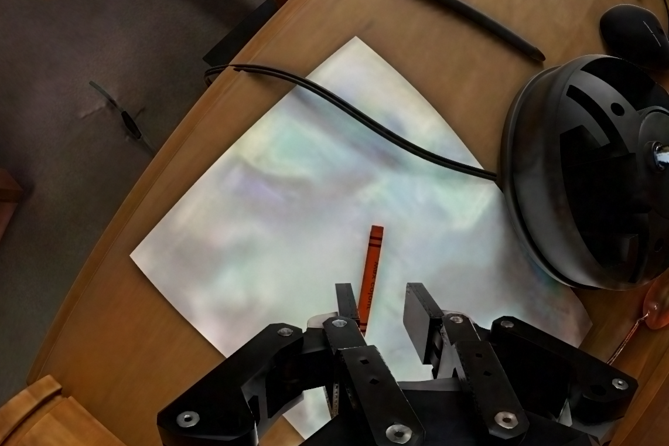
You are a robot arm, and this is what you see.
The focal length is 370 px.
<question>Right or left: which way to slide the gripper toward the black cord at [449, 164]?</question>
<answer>right</answer>
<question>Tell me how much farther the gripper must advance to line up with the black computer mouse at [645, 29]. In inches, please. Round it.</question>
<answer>about 3 in</answer>
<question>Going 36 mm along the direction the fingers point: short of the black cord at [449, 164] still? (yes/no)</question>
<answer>yes</answer>
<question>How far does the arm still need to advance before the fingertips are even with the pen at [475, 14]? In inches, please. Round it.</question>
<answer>about 4 in</answer>
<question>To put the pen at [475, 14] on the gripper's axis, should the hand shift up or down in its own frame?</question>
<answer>up</answer>
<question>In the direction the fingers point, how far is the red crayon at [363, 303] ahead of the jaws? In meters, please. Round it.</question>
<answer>about 0.05 m</answer>
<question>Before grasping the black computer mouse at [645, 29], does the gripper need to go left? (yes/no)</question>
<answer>no</answer>
